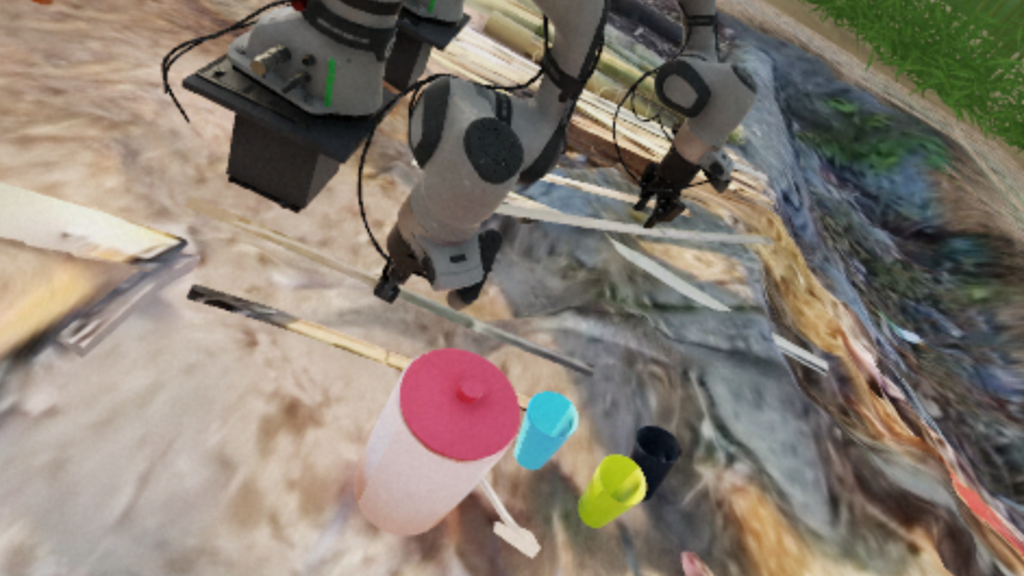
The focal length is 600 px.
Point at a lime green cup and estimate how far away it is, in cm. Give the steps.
Pixel: (614, 490)
Edges: (582, 520), (637, 465)
Span in the image = sqrt((637 - 582)^2 + (520 - 465)^2) = 78 px
Actual span ≈ 10.8 cm
Distance from the camera = focal length * actual span / span in the image = 600 * 10.8 / 78 = 83.1 cm
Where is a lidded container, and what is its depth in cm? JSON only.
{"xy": [420, 485], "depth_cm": 62.3}
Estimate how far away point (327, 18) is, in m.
0.823
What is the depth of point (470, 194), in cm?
61.5
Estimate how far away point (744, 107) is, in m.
1.072
